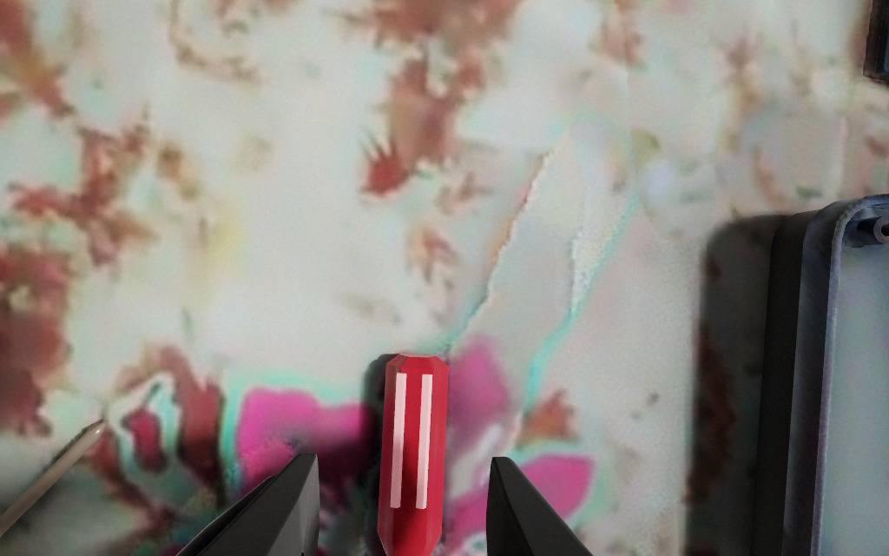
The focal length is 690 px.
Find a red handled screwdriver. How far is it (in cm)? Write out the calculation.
Pixel: (424, 401)
Opposite edges: (381, 453), (444, 456)
Apparent size = √((444 - 381)² + (456 - 453)²) = 63 px
Actual size ≈ 1.3 cm
Depth = focal length · actual size / apparent size = 690 · 1.3 / 63 = 14.2 cm
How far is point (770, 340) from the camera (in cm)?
14.7
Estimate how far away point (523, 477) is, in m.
0.100
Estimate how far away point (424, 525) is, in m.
0.135
